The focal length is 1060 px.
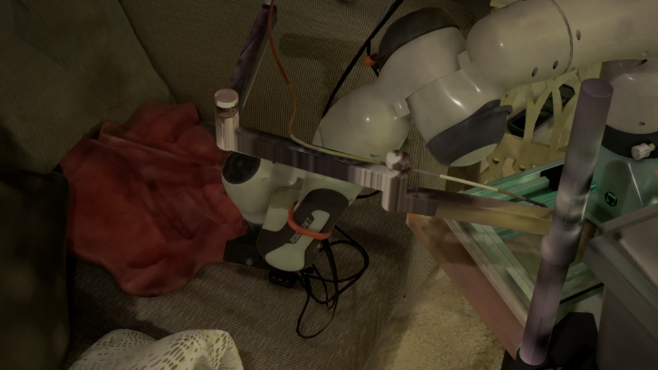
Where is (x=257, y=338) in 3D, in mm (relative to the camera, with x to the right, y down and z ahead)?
(-124, 267, 1845)

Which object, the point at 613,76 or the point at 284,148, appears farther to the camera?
the point at 613,76

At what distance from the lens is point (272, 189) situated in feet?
5.571

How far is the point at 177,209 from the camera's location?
2.054m

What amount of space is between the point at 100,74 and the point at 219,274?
1.428 feet

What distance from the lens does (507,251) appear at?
153.6 cm

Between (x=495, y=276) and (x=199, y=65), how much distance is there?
935 mm

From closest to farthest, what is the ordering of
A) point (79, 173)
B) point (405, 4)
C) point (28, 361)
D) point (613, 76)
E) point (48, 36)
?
point (613, 76) → point (28, 361) → point (48, 36) → point (79, 173) → point (405, 4)

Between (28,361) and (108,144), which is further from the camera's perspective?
(108,144)

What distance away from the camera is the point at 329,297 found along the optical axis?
75.78 inches

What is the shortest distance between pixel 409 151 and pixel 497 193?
0.516 metres

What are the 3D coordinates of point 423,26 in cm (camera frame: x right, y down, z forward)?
(12.2, -20.5, 137.0)

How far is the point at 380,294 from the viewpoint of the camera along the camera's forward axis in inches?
78.01

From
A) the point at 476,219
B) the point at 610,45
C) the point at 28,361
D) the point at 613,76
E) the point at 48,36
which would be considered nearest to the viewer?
the point at 476,219

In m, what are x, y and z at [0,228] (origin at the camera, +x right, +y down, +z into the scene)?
(-0.533, 0.070, 1.721)

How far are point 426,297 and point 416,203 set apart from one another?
128.0cm

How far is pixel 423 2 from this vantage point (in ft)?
7.223

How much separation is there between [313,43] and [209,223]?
0.427 meters

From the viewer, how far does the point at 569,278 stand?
1513mm

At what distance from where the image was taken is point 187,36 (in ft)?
7.254

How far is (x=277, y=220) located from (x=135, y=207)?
0.481 metres

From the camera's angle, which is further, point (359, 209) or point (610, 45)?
point (359, 209)

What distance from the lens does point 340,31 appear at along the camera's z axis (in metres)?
2.125
